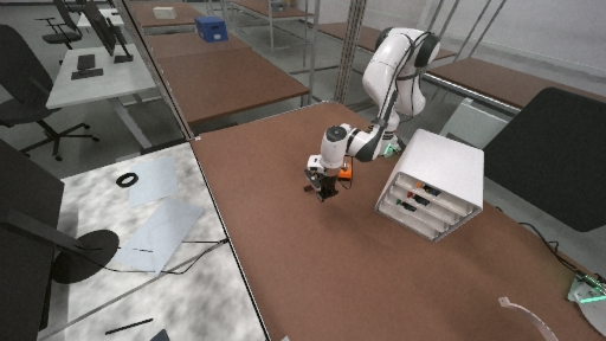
Checking: how far is the paper located at 162,235 from the white curved band located at 537,322?

1329 mm

Checking: how far is the spot at 510,182 from the spot at 388,230?

961 mm

Checking: how far is the spot at 45,201 from the spot at 161,174?

388 mm

